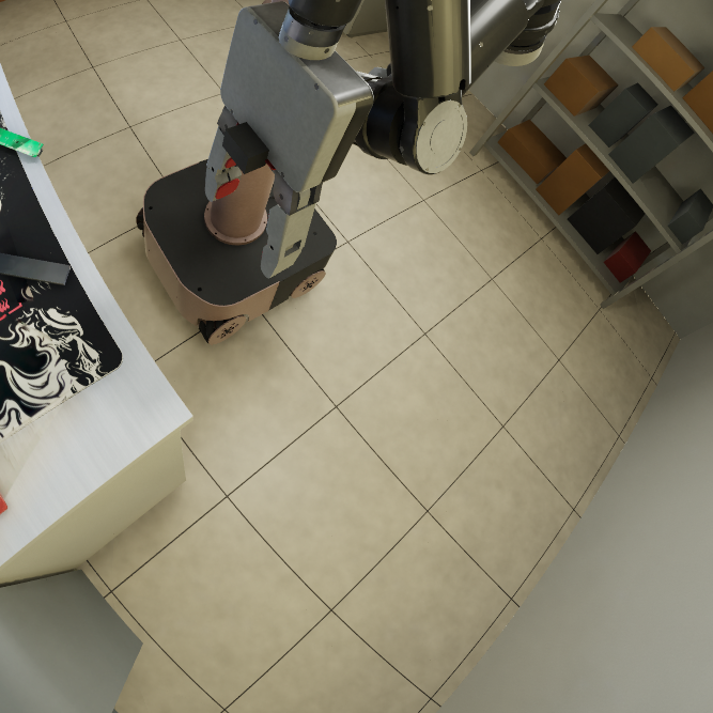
Q: Can you tell me which is farther away, the black dragon desk mat seen at (x=51, y=358) or pixel (x=413, y=679)?
[a] pixel (x=413, y=679)
[b] the black dragon desk mat seen at (x=51, y=358)
A: [a] pixel (x=413, y=679)
Q: Tell me whether pixel (x=319, y=649) is closer to the camera than pixel (x=586, y=397).
[a] Yes
[b] No
A: [a] Yes
Q: When you look at this photo, can you tell me which of the two, pixel (x=128, y=696) or pixel (x=480, y=263), is positioned farther away from the camera that took it?
[a] pixel (x=480, y=263)
[b] pixel (x=128, y=696)
A: [a] pixel (x=480, y=263)
Q: Quick one: depth of pixel (x=411, y=478)?
[a] 4.45 m
[b] 1.57 m
[c] 7.50 m
[d] 2.64 m
A: [b] 1.57 m
Q: quick q: pixel (x=414, y=693) under 2 m from the cam?
[a] No
[b] Yes
A: [b] Yes
Q: Determine the distance from pixel (x=411, y=478) to the black dragon desk mat seen at (x=51, y=358).
[a] 1.19 m
[b] 0.54 m
A: [a] 1.19 m
